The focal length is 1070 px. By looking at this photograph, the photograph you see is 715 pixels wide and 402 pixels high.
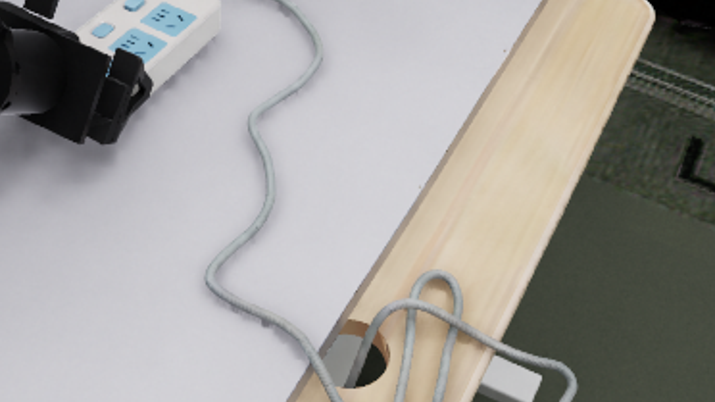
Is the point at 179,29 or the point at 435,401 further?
the point at 179,29

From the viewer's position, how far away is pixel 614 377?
154.8 cm

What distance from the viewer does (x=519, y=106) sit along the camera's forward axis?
0.950 meters

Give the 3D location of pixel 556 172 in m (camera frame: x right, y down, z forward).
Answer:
(0.169, -0.025, 0.898)

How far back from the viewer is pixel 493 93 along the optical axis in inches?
37.75

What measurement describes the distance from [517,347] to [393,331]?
83.7 cm

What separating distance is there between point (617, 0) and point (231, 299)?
560 millimetres

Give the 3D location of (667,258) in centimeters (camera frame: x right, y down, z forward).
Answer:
(51.0, 9.4, 172.0)

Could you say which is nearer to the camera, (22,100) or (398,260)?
(22,100)

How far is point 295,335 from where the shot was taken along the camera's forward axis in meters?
0.717

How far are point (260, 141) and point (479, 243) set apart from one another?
0.617ft

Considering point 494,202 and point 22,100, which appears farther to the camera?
point 494,202

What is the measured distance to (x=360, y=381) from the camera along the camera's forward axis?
150.2 centimetres

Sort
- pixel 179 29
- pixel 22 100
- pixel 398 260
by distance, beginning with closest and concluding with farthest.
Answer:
pixel 22 100 → pixel 398 260 → pixel 179 29

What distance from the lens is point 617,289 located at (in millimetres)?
1665

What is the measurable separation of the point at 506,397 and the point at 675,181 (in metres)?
0.594

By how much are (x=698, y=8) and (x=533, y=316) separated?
0.854 m

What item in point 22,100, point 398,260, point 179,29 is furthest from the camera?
point 179,29

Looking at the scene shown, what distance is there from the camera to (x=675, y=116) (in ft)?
6.450

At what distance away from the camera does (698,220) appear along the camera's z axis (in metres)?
1.787

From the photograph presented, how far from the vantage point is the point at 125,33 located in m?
0.864

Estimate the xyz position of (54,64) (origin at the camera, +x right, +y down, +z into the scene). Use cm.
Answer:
(-20.3, -9.1, 74.0)

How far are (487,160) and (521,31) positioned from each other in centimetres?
15.8
